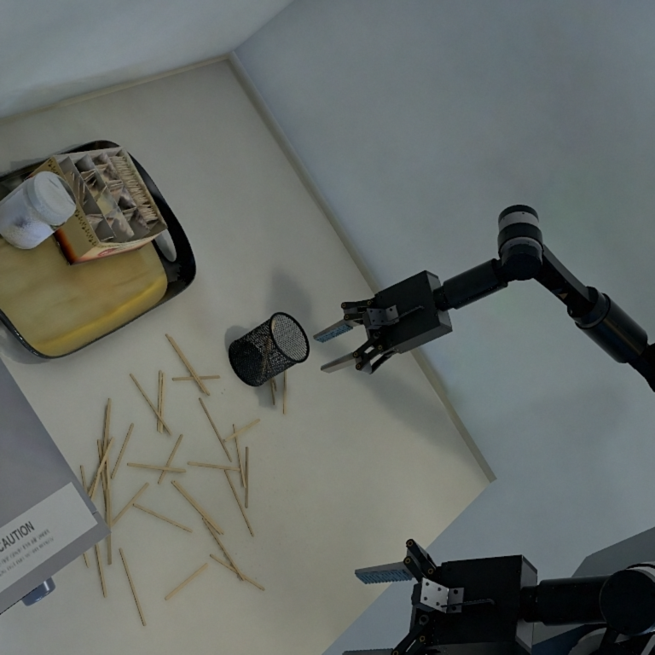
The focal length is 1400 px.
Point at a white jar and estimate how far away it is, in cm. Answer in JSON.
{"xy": [16, 218], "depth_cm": 195.6}
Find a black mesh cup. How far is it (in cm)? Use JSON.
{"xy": [248, 355], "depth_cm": 222.5}
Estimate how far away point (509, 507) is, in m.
2.686
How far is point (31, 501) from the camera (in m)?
1.431
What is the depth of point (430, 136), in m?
2.540
